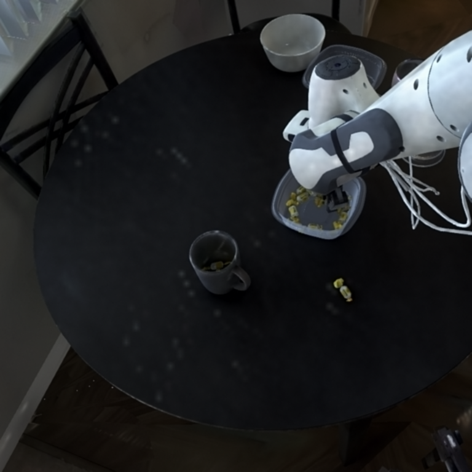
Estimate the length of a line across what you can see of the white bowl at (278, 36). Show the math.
True size: about 15.0 cm
Edges: (261, 43), (322, 43)
Apparent size = 322 - 261 = 61 px
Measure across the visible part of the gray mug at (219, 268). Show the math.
True size: about 12.3 cm
Edges: (206, 232), (228, 292)
Apparent size = sqrt((228 - 206)^2 + (292 - 232)^2) = 64 px
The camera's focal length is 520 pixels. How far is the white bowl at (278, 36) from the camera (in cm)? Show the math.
Depth = focal length * true size / apparent size = 520 * 15.0 / 61 = 127.9 cm
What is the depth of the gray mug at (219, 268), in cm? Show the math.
Depth = focal length * true size / apparent size = 520 * 12.3 / 64 = 99.9 cm
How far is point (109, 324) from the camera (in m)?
1.002
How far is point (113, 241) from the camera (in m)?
1.109
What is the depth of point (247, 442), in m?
1.558
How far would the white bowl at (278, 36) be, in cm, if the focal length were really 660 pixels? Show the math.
Depth = focal length * true size / apparent size = 660 * 15.0 / 61 = 162.3 cm
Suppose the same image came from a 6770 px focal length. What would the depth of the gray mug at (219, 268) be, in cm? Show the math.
Depth = focal length * true size / apparent size = 6770 * 12.3 / 64 = 1301.1 cm
